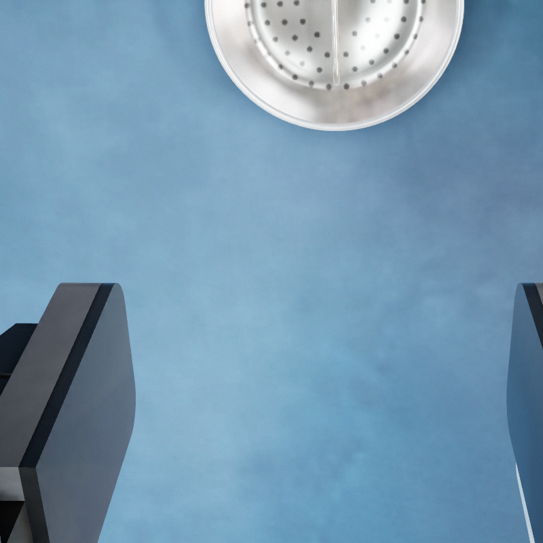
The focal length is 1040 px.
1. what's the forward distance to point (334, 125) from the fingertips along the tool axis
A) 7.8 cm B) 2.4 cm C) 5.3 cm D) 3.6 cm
A
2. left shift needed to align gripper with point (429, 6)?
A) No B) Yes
A
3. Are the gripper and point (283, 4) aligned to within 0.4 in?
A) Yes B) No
B
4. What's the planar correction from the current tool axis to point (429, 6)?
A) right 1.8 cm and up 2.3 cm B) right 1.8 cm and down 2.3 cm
A
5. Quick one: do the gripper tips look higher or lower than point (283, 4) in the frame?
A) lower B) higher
A
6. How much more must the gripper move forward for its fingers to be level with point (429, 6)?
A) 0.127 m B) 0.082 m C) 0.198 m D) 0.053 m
B
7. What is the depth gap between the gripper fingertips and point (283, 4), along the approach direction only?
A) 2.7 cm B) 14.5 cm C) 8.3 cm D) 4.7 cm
C
